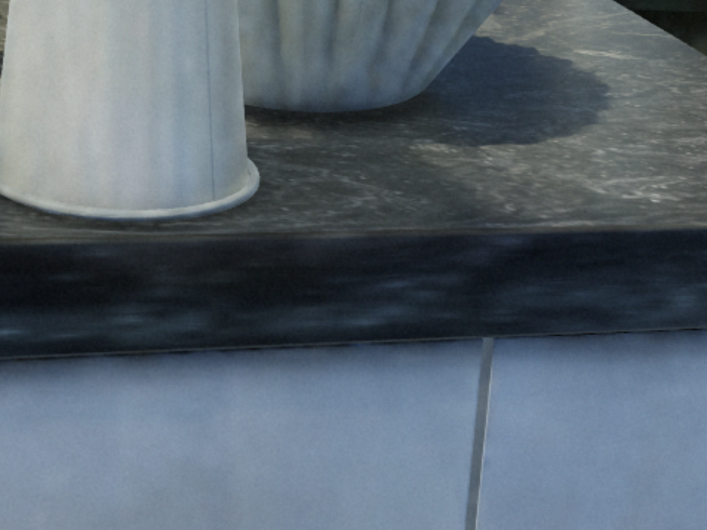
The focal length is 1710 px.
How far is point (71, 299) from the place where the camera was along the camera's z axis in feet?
1.675

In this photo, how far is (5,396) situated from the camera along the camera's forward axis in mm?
526

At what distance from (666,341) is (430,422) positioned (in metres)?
0.086

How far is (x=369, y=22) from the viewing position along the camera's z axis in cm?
59.9

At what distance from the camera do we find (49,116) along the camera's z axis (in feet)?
1.698

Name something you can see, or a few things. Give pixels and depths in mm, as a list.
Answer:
- paper cup [82, 12]: 506 mm
- white coffee filters [332, 70]: 618 mm

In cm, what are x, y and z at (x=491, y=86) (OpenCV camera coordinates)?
(5.6, -7.3, 69.9)

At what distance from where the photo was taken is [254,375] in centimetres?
54.5

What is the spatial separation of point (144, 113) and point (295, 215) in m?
0.058

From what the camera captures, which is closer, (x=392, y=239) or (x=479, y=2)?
(x=392, y=239)

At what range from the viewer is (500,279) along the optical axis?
545mm

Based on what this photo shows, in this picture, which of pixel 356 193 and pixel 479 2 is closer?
pixel 356 193

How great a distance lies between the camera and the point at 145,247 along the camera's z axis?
510mm

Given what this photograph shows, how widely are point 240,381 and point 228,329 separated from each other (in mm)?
25

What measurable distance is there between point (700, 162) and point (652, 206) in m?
0.061

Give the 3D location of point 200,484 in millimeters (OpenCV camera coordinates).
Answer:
(-49, 71, 555)

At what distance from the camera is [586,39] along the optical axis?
2.598 ft
